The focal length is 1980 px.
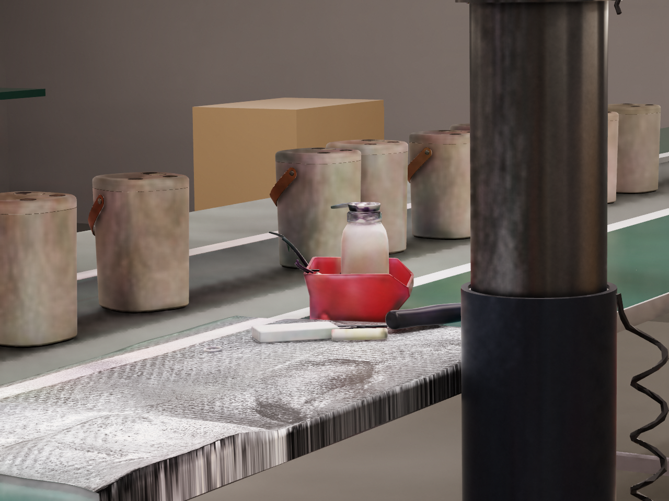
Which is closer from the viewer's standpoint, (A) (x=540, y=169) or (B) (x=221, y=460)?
(B) (x=221, y=460)

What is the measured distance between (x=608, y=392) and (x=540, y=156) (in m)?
0.249

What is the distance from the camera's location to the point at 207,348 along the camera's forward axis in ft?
7.064

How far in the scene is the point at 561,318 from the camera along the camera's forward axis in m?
1.917

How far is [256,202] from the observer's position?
3671mm

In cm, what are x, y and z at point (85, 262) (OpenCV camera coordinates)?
(-36.5, 1.8, 289.4)

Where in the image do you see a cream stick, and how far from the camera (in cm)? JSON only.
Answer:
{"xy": [382, 334], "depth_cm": 218.7}

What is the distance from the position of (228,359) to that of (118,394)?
0.205 meters

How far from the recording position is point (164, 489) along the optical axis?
161.4 cm

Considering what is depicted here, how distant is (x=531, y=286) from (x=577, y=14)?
0.267 meters

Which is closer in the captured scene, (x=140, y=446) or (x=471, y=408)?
(x=140, y=446)

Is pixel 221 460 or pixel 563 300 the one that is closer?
pixel 221 460

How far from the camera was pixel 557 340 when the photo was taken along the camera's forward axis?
1.919 meters

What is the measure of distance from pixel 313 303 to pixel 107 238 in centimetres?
32.8

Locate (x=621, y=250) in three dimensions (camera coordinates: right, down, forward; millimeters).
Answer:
(430, 0, 2955)

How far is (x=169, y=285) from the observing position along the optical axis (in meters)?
2.518

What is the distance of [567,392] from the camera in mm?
1928

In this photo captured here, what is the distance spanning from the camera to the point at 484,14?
191.6 cm
